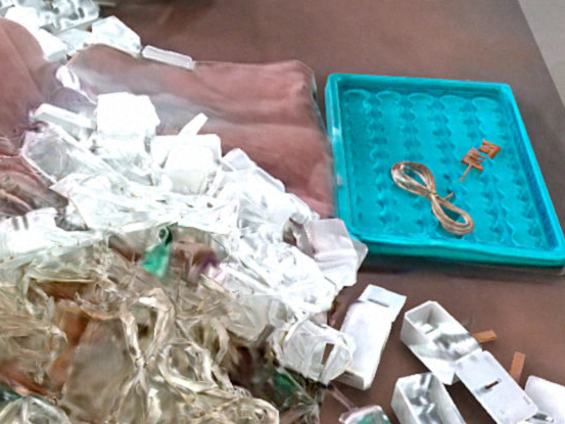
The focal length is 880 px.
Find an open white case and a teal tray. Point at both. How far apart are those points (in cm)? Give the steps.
Open white case: at (509, 409), depth ≈ 28.8 cm
Teal tray: at (374, 208), depth ≈ 36.7 cm
Gap in the image plane ≈ 7.1 cm
Depth gap = 36.7 − 28.8 = 7.9 cm
Distance = √(gap in the image plane² + depth gap²) = √(7.1² + 7.9²) = 10.6 cm
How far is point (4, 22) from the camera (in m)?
0.36
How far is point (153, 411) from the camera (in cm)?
25.7
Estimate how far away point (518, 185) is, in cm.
38.6
